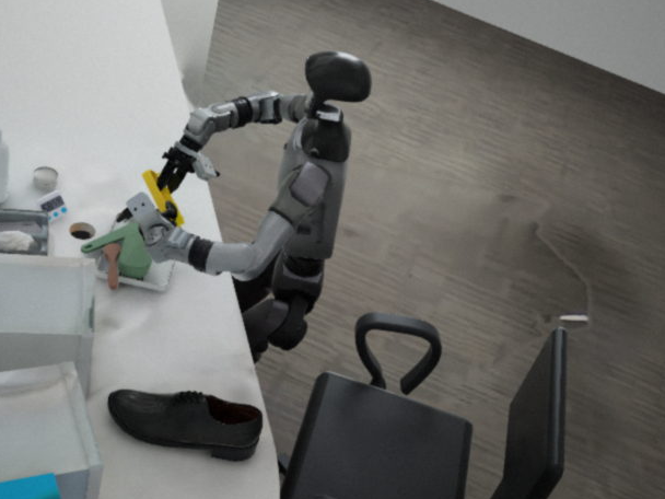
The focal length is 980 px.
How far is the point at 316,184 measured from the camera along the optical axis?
6.432 feet

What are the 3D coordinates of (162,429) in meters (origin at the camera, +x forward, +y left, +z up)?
(1.825, 0.317, -0.335)

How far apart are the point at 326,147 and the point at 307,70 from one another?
17.1 centimetres

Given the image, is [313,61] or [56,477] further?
[313,61]

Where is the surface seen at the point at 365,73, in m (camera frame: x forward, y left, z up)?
(1.930, -0.066, 0.346)

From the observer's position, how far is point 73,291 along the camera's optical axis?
183.9 cm

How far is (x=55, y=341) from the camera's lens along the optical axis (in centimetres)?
176.4

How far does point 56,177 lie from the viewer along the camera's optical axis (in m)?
2.31

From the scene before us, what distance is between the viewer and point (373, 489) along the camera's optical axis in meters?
2.28

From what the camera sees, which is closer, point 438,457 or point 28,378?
point 28,378

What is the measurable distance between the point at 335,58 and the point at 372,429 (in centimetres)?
96.1

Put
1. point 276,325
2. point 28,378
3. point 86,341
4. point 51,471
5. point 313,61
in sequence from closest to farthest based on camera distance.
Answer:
1. point 51,471
2. point 28,378
3. point 86,341
4. point 313,61
5. point 276,325

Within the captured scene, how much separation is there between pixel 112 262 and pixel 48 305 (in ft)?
1.13

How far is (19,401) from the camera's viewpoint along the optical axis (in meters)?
1.63

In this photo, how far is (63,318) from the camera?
5.847 feet

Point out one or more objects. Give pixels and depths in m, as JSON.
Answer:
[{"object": "black leather shoe", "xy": [151, 410], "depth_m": 1.827}, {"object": "white crumpled tissue", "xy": [24, 241], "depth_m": 2.068}]

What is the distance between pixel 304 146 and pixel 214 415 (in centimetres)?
57.4

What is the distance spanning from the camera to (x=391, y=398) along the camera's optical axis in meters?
2.51
